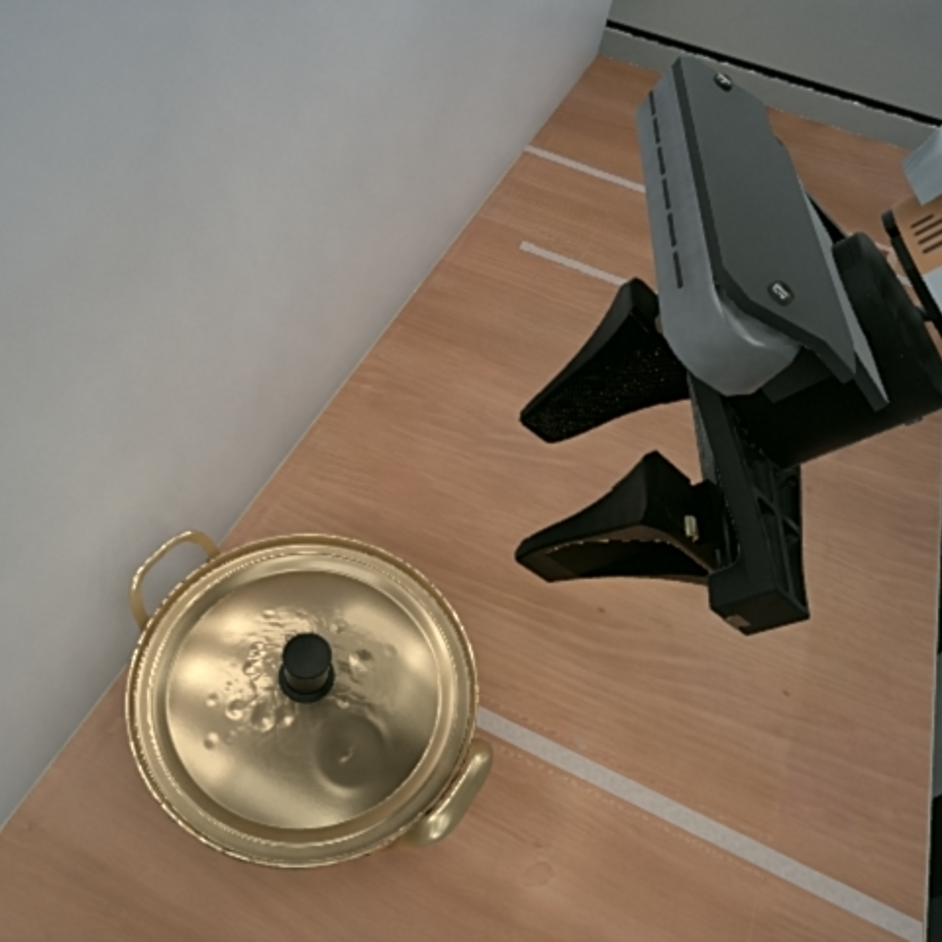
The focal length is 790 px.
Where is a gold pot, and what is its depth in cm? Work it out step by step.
Position in the image: (430, 835)
Edge pixels: (408, 849), (492, 750)
Span in pixels = √((492 - 408)² + (849 - 750)²) = 130 px
True span ≈ 5.7 cm
Depth = focal length · true span / span in pixels = 790 · 5.7 / 130 = 34.6 cm
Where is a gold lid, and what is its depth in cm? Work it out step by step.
Position in the image: (254, 725)
Edge pixels: (126, 701), (478, 701)
Span in pixels = 478 - 126 = 352 px
True span ≈ 17.0 cm
Depth = focal length · true span / span in pixels = 790 · 17.0 / 352 = 38.2 cm
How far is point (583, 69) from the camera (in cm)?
99.0
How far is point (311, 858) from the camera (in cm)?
34.0
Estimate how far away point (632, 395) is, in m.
0.313
